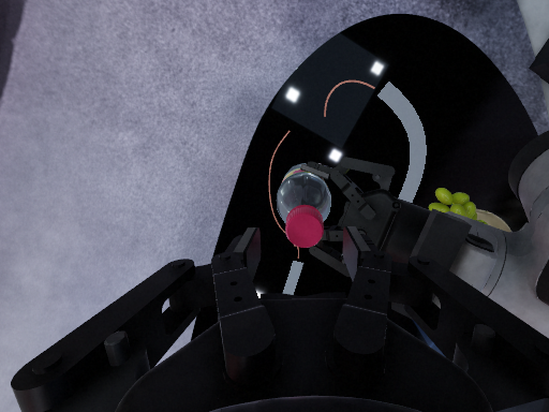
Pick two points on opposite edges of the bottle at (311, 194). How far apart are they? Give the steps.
Real size ≈ 5.8 cm
Edge pixels: (276, 194), (331, 194)
Size in pixels = 331 - 276 = 55 px
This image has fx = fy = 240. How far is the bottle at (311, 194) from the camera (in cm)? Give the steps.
Depth = focal length * real size / size in pixels = 240 * 5.8 / 55 = 25.3 cm
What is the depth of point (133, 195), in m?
0.795
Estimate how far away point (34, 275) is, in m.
0.855
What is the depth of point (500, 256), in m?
0.210
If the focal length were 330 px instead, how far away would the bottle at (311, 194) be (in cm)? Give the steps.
Depth = focal length * real size / size in pixels = 330 * 5.8 / 55 = 34.8 cm
